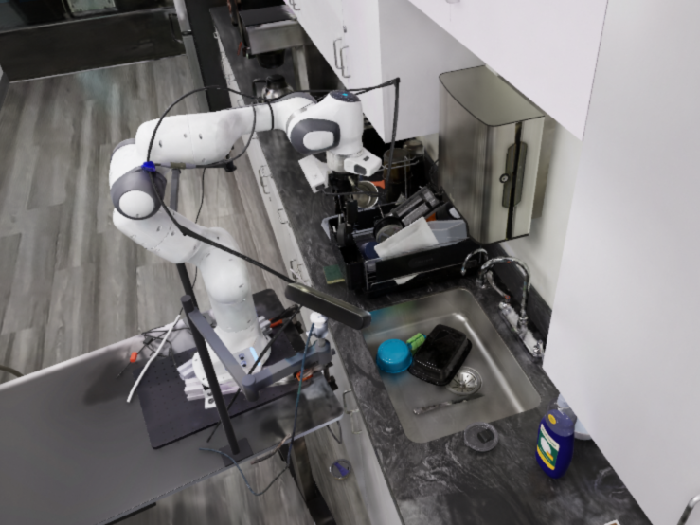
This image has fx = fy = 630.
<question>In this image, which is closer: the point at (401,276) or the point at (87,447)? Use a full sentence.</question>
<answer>Of the point at (401,276) and the point at (87,447), the lower depth value goes to the point at (87,447).</answer>
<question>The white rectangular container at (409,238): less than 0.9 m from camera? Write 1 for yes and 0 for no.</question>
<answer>0</answer>
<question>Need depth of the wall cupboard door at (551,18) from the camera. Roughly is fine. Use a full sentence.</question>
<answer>The distance between the lens and the wall cupboard door at (551,18) is 0.9 m.</answer>
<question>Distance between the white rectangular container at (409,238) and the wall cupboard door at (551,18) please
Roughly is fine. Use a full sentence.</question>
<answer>The vector from the white rectangular container at (409,238) to the wall cupboard door at (551,18) has a length of 1.1 m.</answer>
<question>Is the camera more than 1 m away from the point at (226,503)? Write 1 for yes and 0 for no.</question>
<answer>1</answer>
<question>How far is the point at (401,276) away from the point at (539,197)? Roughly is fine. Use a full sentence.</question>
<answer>A straight line from the point at (401,276) to the point at (539,197) would be 0.5 m long.</answer>
